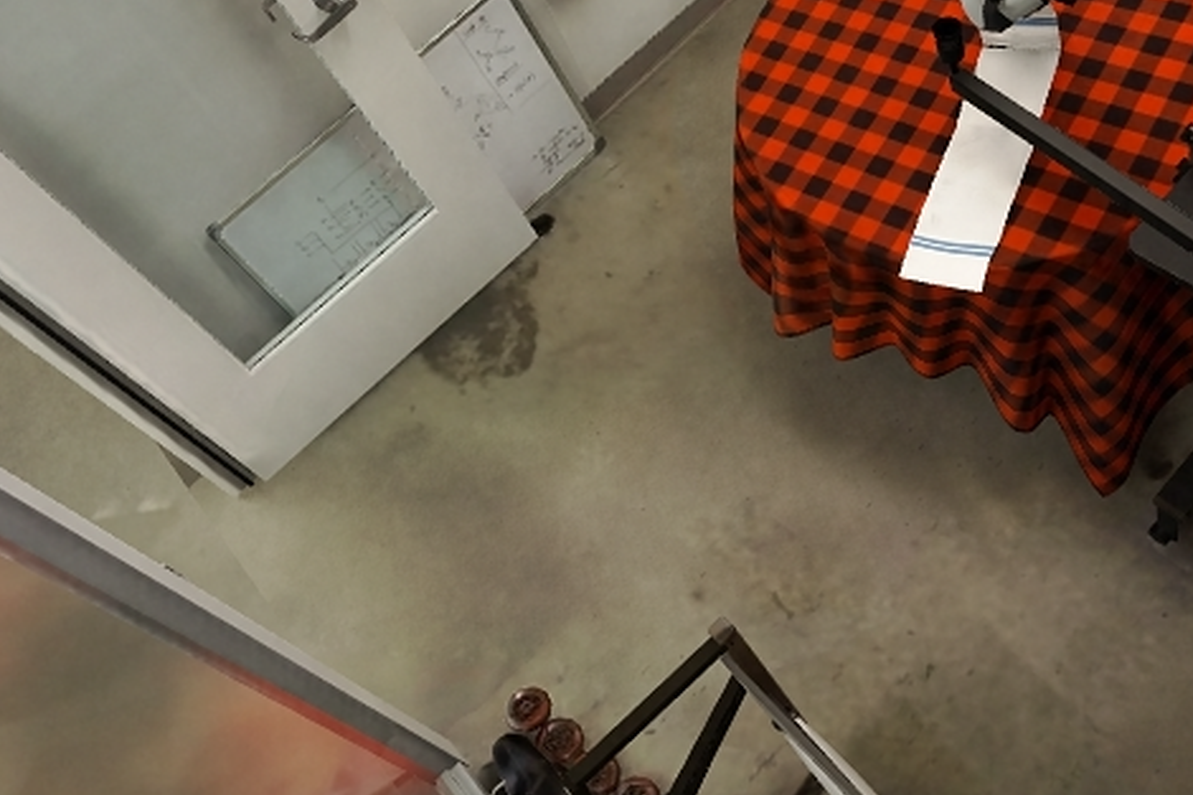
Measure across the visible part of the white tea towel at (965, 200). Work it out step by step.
Physical size ~ 13.8 cm
Opposite edges: (931, 188), (1007, 216)
Size in pixels = sqrt((1007 - 931)**2 + (216 - 188)**2) = 81 px
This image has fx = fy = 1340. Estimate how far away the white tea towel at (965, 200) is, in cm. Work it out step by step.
Depth = focal length * physical size / size in pixels = 1340 * 13.8 / 81 = 228.3 cm
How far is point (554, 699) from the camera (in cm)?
278.7
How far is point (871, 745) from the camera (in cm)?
254.2
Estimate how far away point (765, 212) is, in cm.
270.3
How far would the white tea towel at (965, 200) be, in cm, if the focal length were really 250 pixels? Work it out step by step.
Depth = focal length * physical size / size in pixels = 250 * 13.8 / 81 = 42.6 cm
